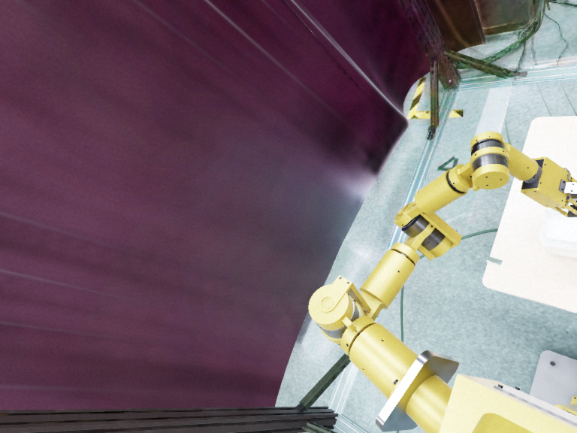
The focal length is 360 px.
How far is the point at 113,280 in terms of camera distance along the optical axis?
1.491 metres

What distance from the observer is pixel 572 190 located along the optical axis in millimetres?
799

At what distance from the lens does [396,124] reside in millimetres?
2242

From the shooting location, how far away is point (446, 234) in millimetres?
904

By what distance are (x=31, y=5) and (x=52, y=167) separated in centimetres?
51.6

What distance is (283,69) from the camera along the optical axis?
5.644 feet

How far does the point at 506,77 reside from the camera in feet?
6.458

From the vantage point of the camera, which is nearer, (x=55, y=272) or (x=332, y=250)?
(x=55, y=272)

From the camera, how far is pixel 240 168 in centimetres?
176.1

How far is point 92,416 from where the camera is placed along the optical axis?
1.026 metres

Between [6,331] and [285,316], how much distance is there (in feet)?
4.415

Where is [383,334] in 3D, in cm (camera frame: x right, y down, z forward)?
(19.3, 23.8, 73.1)

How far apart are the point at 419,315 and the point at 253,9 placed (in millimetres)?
1630

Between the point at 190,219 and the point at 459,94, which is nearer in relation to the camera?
the point at 190,219

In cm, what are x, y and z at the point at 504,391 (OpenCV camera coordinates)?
(33.0, 26.7, 55.1)

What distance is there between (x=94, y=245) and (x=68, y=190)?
24.8 cm

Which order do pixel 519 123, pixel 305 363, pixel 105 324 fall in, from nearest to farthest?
pixel 105 324, pixel 519 123, pixel 305 363
